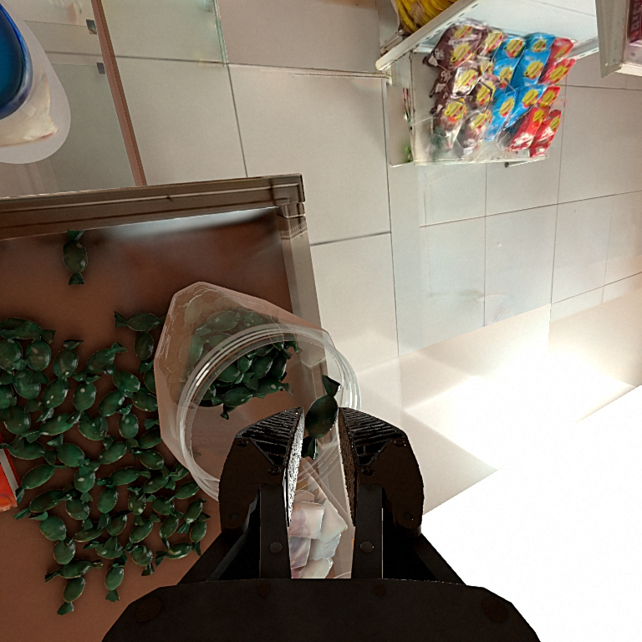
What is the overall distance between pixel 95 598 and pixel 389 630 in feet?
1.534

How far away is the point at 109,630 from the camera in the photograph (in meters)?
0.064

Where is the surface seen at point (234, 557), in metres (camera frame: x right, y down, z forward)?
(-0.026, 0.071, 0.104)

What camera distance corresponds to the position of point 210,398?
30.6cm

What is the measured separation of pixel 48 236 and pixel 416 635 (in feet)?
1.181

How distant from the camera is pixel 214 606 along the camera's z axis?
0.068 m

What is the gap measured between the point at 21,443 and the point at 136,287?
0.165m

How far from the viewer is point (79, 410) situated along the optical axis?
321 millimetres

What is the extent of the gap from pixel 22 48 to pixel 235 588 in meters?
0.459

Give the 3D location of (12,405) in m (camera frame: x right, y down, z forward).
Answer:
(-0.265, 0.072, 0.298)

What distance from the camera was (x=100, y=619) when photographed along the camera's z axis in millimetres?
380

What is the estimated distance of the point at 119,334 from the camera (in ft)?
1.087

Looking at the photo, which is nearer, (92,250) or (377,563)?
(377,563)

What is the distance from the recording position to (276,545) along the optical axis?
98mm

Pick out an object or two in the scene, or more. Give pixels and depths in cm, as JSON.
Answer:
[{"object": "green candy", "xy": [324, 410], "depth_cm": 19.3}]

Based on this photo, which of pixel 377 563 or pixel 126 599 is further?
pixel 126 599

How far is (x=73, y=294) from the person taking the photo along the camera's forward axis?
12.14 inches

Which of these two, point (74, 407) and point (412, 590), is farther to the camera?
point (74, 407)
